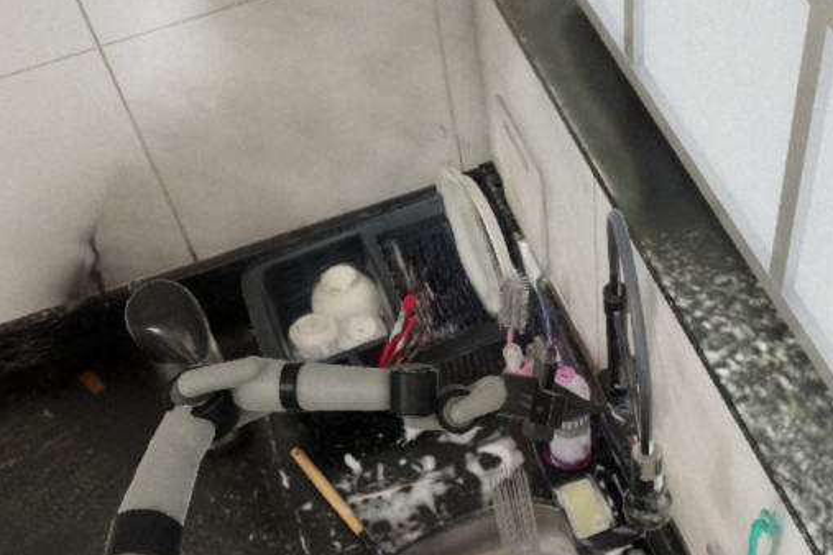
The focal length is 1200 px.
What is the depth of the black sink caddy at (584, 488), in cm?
190.0
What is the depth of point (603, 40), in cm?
162.9
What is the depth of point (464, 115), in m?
2.115
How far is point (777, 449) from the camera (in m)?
1.237
